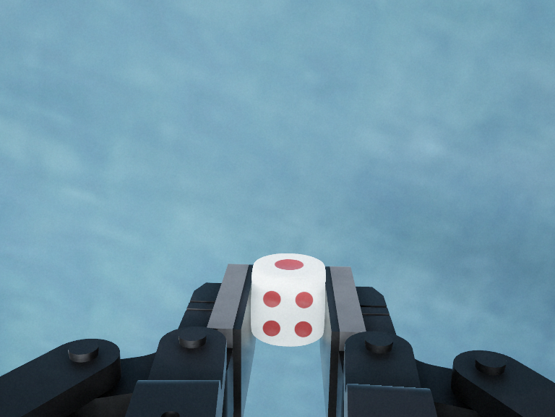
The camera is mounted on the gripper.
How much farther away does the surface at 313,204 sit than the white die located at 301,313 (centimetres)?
8.0 cm
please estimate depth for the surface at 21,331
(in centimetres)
24.3 cm
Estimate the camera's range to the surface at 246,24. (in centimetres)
20.9 cm
